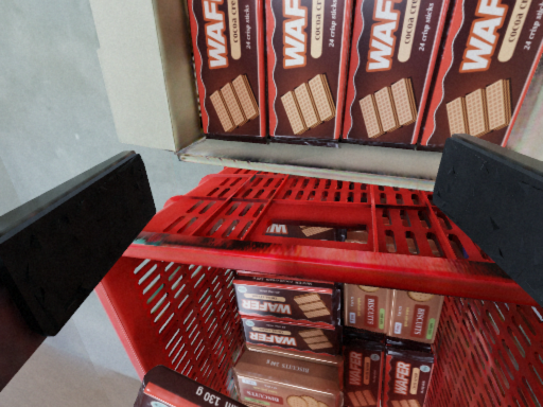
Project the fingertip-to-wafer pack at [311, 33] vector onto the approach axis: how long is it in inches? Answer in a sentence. Ignoring sideways offset, the wafer pack at [311, 33] is ahead of the fingertips along the gripper's axis by 9.6 in.
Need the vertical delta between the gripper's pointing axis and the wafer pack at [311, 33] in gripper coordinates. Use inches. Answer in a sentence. For the arm to point straight at the wafer pack at [311, 33], its up/down shift in the gripper's own frame is 2.3 in up.
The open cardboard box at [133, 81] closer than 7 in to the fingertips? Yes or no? No
